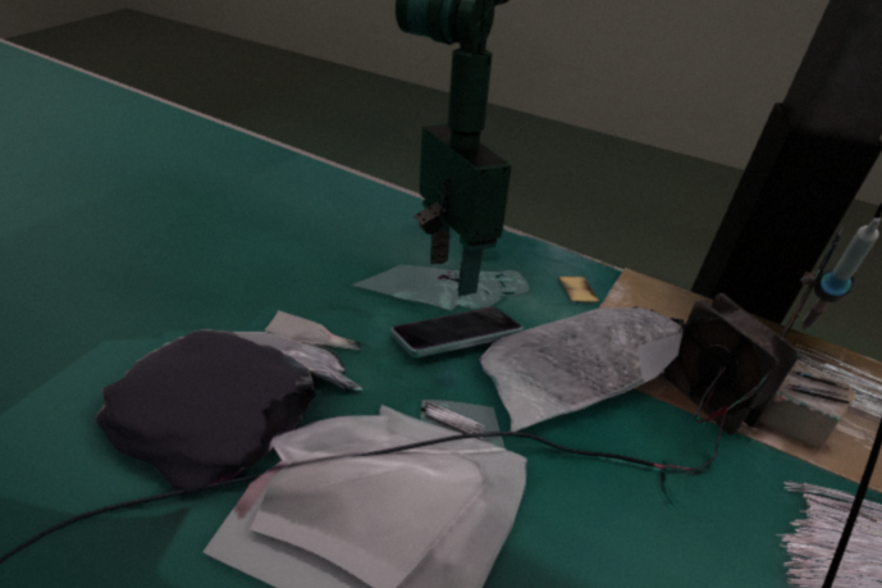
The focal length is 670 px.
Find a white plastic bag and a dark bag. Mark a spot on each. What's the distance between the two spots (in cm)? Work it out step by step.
White plastic bag: at (329, 506), depth ≈ 64.1 cm
Dark bag: at (183, 416), depth ≈ 67.8 cm
Gap across the image ≈ 17.4 cm
Depth gap = 67.8 - 64.1 = 3.7 cm
Straight-line distance = √(gap across the image² + depth gap²) = √(17.4² + 3.7²) = 17.8 cm
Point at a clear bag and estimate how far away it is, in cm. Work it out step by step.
Position in the image: (414, 279)
Edge pixels: (356, 283), (524, 292)
Size in the image = √((524 - 356)² + (292 - 283)²) = 168 px
Physical size ≈ 24.7 cm
Depth = focal length × physical size / size in the image = 670 × 24.7 / 168 = 98.5 cm
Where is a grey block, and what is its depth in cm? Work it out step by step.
Position in the image: (805, 428)
Edge pixels: (792, 437), (820, 381)
Size in the image = √((820 - 792)² + (437 - 381)²) = 63 px
Physical size ≈ 7.5 cm
Depth = focal length × physical size / size in the image = 670 × 7.5 / 63 = 79.8 cm
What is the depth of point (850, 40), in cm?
93.4
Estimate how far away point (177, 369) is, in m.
0.723
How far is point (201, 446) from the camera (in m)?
0.661
